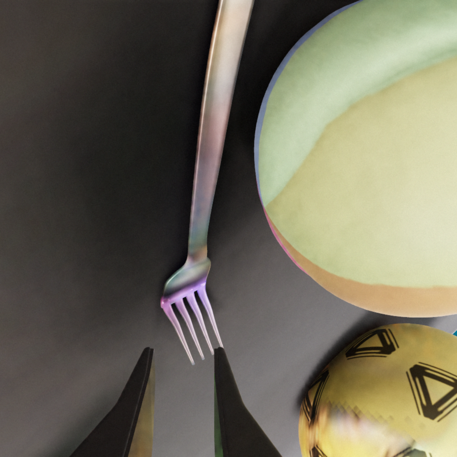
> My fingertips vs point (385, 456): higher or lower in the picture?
higher
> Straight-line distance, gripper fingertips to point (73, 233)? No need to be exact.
6 cm
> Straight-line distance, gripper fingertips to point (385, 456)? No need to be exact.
26 cm
